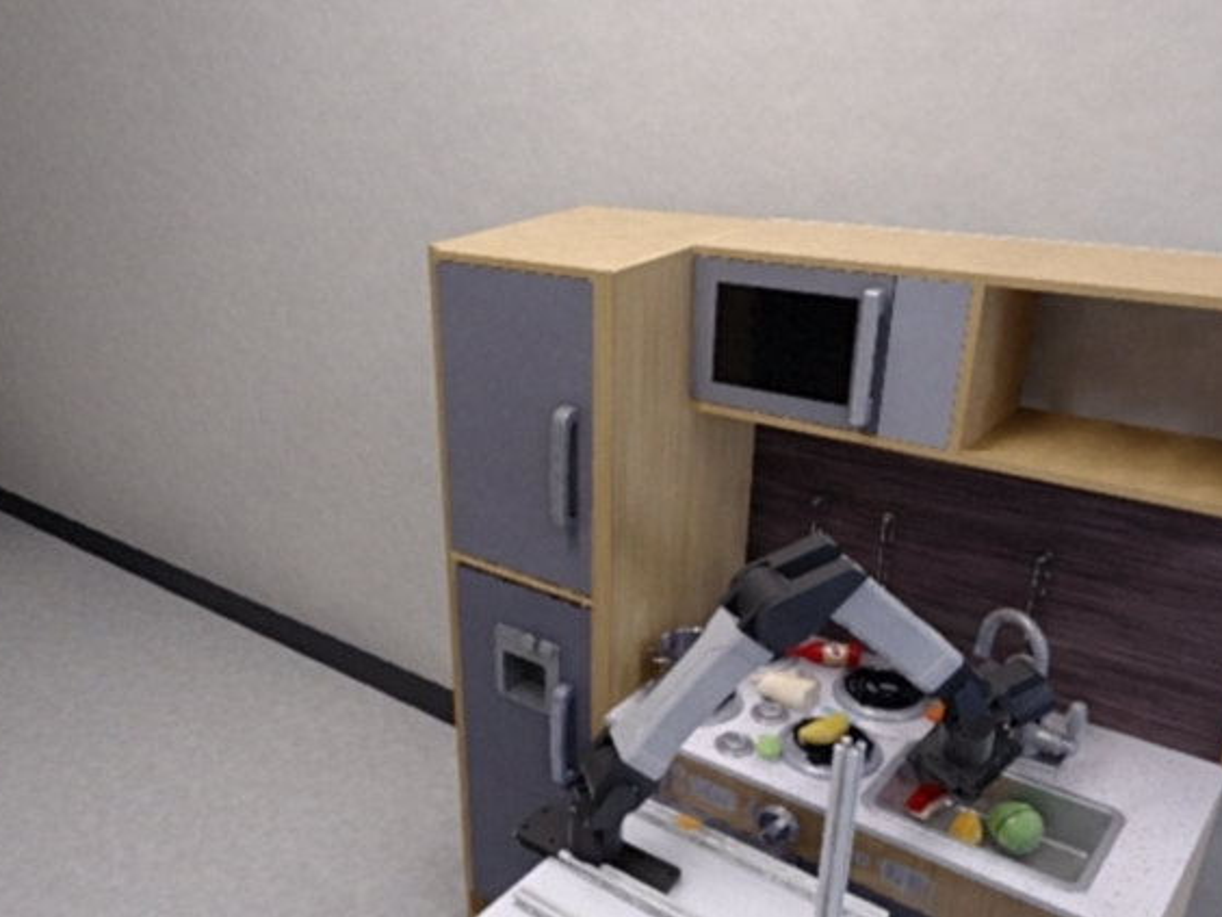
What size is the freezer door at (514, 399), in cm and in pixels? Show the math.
Physical span ~ 42.3 cm
Endpoints: (514, 269), (514, 569)
Span in pixels = 569 - 269 = 300 px
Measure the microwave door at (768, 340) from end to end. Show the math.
Physical span ~ 25.7 cm
Endpoints: (693, 331), (887, 355)
Span in pixels = sqrt((887 - 693)**2 + (355 - 331)**2) = 195 px
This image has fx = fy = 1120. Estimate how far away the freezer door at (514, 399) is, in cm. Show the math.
Depth = focal length * physical span / span in pixels = 1120 * 42.3 / 300 = 157.9 cm
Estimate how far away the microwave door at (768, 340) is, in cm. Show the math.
Depth = focal length * physical span / span in pixels = 1120 * 25.7 / 195 = 147.6 cm
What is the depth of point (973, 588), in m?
1.55
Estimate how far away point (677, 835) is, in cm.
135.3
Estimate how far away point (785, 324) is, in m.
1.38
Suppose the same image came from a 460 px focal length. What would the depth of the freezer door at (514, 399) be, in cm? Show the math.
Depth = focal length * physical span / span in pixels = 460 * 42.3 / 300 = 64.9 cm
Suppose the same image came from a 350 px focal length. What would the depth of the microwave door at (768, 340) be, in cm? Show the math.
Depth = focal length * physical span / span in pixels = 350 * 25.7 / 195 = 46.1 cm
